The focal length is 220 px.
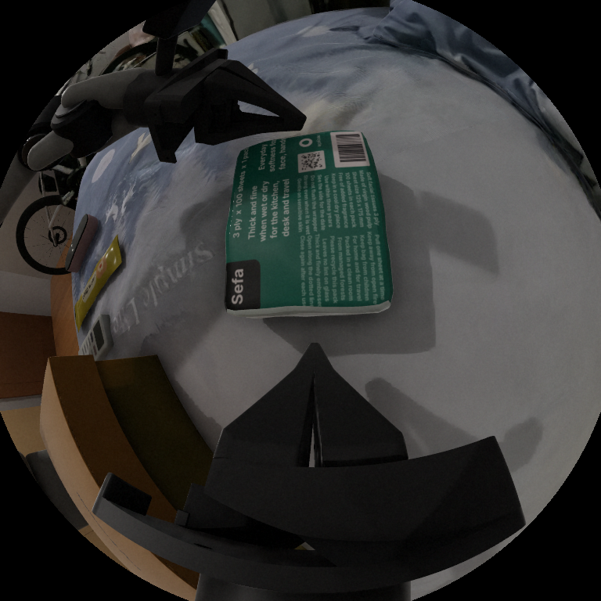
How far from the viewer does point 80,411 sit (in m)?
0.079

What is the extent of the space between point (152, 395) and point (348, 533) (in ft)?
0.628

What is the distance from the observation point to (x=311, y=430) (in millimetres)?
87

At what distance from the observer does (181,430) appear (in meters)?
0.151

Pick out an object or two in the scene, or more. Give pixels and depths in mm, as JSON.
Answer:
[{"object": "white remote control", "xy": [99, 341], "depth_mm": 194}, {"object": "yellow snack packet", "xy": [107, 266], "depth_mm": 207}, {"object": "black pink rounded block", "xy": [90, 221], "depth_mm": 233}, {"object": "green white package", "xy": [294, 236], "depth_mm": 118}]

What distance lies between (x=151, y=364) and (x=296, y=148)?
21.9cm

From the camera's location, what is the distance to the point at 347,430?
44 millimetres

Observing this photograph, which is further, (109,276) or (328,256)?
(109,276)

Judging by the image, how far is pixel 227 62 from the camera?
0.275 ft

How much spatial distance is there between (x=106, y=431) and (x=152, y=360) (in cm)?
9.3

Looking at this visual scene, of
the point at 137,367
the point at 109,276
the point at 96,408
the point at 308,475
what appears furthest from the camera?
the point at 109,276

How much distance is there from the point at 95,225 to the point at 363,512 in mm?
454

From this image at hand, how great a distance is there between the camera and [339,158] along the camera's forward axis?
0.116 meters

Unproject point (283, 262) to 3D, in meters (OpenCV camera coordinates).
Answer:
(-0.009, -0.020, 0.117)

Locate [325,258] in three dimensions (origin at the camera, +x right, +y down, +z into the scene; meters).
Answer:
(0.013, -0.022, 0.113)

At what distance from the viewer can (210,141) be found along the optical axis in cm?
13.6

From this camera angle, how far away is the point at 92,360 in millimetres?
111

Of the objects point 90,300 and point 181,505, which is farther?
point 90,300
